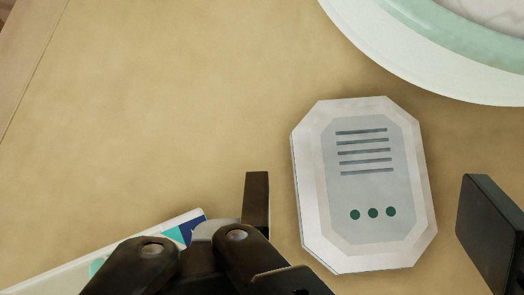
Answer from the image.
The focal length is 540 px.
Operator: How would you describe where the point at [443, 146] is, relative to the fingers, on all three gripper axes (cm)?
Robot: 3.9 cm right, then 0.2 cm up, then 3.9 cm forward
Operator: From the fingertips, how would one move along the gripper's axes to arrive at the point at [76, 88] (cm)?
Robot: 10.2 cm left, then 2.3 cm up, then 4.5 cm forward
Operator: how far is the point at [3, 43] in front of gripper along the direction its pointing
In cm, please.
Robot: approximately 5.6 cm
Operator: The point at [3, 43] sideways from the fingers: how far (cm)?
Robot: 13.3 cm left
